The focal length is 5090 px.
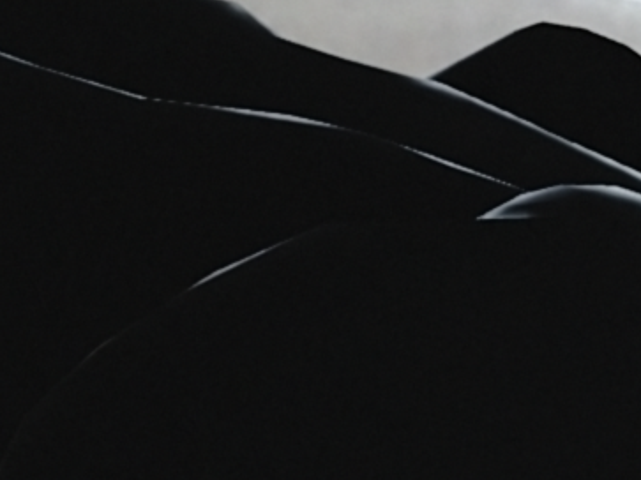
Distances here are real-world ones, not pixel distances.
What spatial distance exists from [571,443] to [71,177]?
105 millimetres

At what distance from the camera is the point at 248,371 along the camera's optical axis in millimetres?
521

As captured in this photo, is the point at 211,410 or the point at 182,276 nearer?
the point at 211,410

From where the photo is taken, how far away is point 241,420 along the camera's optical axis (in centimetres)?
51.9

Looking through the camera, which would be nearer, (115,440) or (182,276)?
(115,440)

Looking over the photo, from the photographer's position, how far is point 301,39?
2.468ft

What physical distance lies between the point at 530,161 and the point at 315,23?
129mm

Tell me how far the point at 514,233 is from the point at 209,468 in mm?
41

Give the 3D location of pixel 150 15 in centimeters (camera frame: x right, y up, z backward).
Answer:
(-2.2, 2.9, -66.2)

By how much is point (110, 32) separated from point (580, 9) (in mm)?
116

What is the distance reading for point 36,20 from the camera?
66.6 cm

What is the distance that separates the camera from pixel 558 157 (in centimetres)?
63.7

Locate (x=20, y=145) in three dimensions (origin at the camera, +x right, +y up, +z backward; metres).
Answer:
(-0.037, 0.012, -0.626)

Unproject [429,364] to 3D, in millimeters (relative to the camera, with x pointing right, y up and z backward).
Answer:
(11, -13, -521)

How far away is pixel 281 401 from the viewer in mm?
519

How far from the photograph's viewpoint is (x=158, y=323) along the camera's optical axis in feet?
1.736

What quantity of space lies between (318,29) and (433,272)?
236 millimetres

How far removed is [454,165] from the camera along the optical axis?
2.001 ft

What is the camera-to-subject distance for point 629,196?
542 mm

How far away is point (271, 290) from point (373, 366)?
0.014 meters
